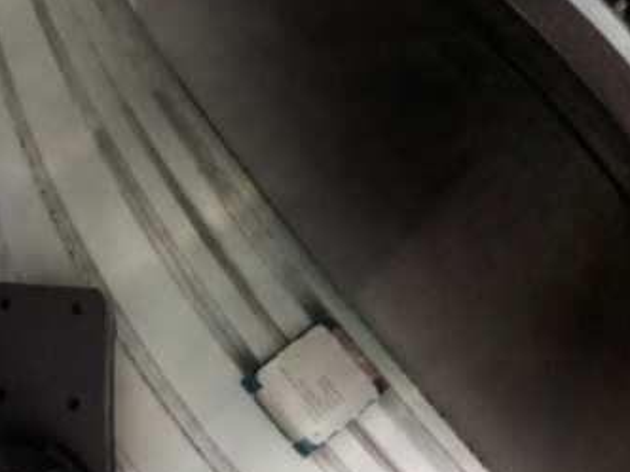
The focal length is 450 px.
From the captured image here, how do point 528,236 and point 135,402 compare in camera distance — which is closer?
point 528,236

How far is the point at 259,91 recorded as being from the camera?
0.138 meters

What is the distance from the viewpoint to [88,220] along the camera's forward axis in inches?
8.32

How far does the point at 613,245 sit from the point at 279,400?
0.164 metres

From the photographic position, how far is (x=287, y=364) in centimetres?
19.2

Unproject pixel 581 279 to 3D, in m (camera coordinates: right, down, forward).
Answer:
(0.040, 0.006, 0.059)

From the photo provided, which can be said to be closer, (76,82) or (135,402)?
(135,402)

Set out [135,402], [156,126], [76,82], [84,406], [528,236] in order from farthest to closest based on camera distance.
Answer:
1. [76,82]
2. [156,126]
3. [135,402]
4. [84,406]
5. [528,236]

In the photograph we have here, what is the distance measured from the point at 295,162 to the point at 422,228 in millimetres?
64

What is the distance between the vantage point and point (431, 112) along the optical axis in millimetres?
69

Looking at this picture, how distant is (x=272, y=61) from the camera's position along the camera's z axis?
114 mm

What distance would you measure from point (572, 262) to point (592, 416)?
4.3cm

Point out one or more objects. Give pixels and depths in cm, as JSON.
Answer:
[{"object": "open computer case", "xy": [389, 129], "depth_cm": 8.5}, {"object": "cpu", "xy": [312, 370], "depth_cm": 19.2}]

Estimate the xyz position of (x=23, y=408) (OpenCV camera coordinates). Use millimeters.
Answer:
(-131, 72, 160)

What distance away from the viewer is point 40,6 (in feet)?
0.883

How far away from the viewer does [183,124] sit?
0.244 m

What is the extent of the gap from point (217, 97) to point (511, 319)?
0.153 metres

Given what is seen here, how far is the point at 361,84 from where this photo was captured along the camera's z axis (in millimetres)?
83
